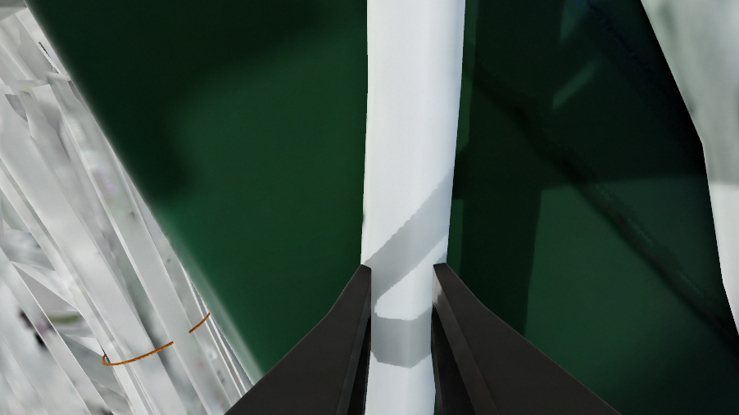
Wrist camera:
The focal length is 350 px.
* **fingers to the white strip located at [714, 54] forward along the tool axis:** 0.040 m.
* **the white strip located at [714, 54] horizontal side vs hand:** Right.
